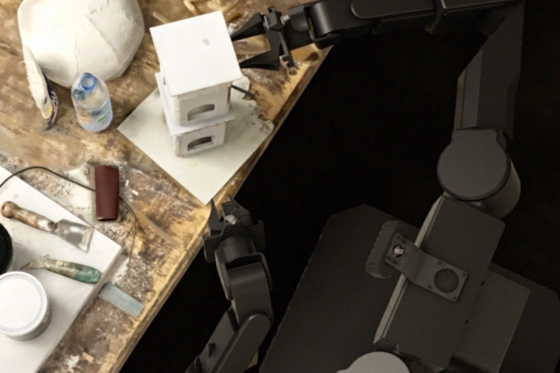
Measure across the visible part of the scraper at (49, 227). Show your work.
Real size ≈ 17.5 cm
Edges: (0, 211), (89, 240)
Size in pixels = √((89 − 0)² + (240 − 211)²) = 94 px
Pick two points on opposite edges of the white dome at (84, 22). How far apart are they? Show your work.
Real size ≈ 24.2 cm
Edges: (20, 35), (141, 12)
Size in pixels = √((141 − 20)² + (35 − 12)²) = 123 px
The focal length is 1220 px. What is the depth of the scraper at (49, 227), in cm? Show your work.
Depth = focal length × real size ÷ size in pixels = 1220 × 17.5 ÷ 94 = 227.1 cm
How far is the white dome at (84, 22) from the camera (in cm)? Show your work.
Depth = focal length × real size ÷ size in pixels = 1220 × 24.2 ÷ 123 = 240.0 cm
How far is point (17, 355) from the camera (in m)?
2.237
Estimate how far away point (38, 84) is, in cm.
221.7
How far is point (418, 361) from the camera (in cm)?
194.2
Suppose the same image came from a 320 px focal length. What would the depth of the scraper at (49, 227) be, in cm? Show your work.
Depth = focal length × real size ÷ size in pixels = 320 × 17.5 ÷ 94 = 59.6 cm
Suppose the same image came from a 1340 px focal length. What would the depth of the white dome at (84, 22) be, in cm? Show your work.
Depth = focal length × real size ÷ size in pixels = 1340 × 24.2 ÷ 123 = 263.6 cm
